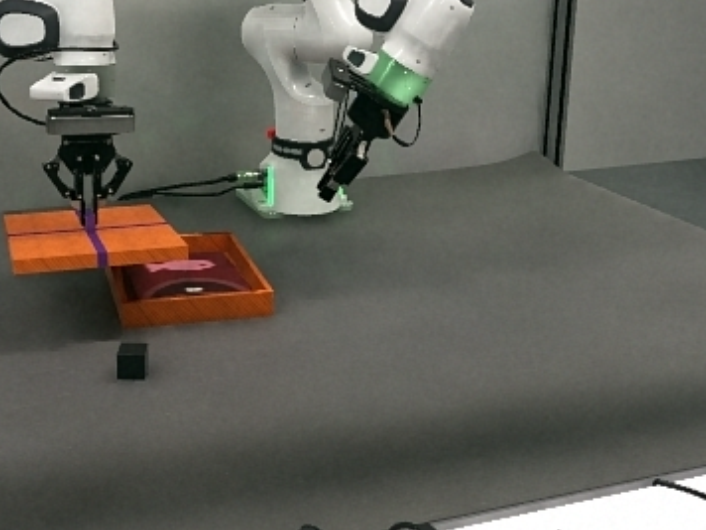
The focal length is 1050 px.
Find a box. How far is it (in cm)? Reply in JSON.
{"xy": [179, 314], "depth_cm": 154.0}
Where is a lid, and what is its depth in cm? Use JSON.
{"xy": [52, 241], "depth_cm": 149.7}
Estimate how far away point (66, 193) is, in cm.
153.3
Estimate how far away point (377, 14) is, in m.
1.517
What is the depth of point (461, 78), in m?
2.358
